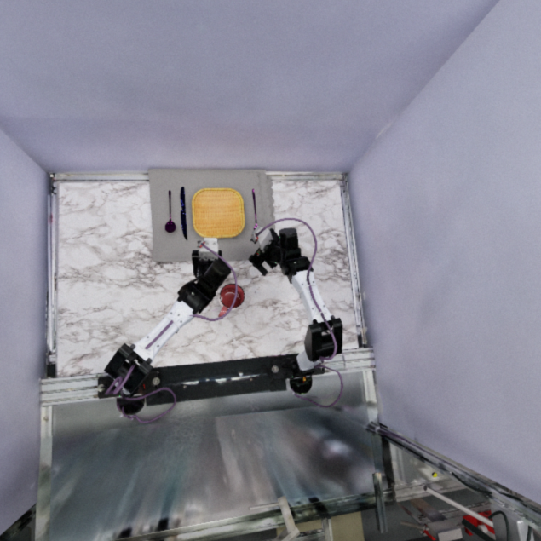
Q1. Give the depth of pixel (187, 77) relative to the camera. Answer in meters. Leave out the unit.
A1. 0.920

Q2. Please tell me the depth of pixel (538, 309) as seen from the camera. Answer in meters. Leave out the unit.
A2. 0.721

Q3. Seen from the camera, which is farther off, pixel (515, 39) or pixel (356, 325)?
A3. pixel (356, 325)

